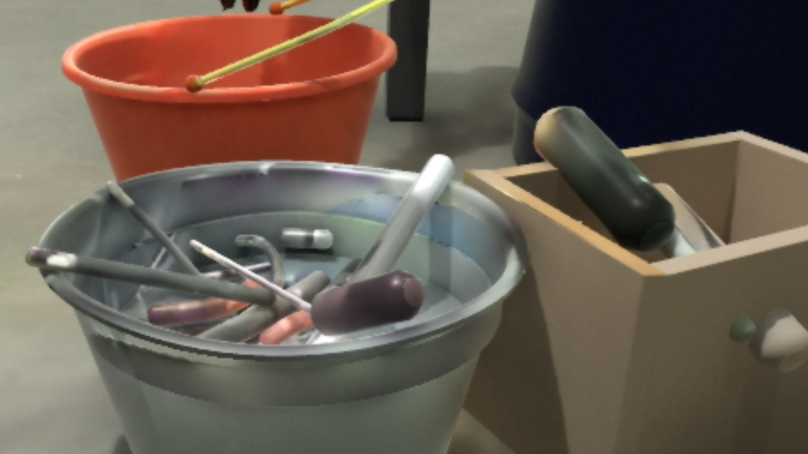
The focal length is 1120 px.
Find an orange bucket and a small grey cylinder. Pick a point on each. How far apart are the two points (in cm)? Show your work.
Orange bucket: pixel (197, 120), depth ≈ 93.0 cm
Small grey cylinder: pixel (297, 237), depth ≈ 82.8 cm
Difference in the image plane ≈ 13.1 cm
Depth difference = 93.0 − 82.8 = 10.2 cm
Total distance = √(difference in the image plane² + depth difference²) = √(13.1² + 10.2²) = 16.6 cm
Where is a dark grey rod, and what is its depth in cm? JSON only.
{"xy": [38, 257], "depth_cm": 64.9}
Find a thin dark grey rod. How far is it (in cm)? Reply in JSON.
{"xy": [158, 235], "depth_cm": 77.5}
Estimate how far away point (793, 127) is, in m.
1.043
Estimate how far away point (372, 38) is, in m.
1.091
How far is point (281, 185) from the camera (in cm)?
84.6
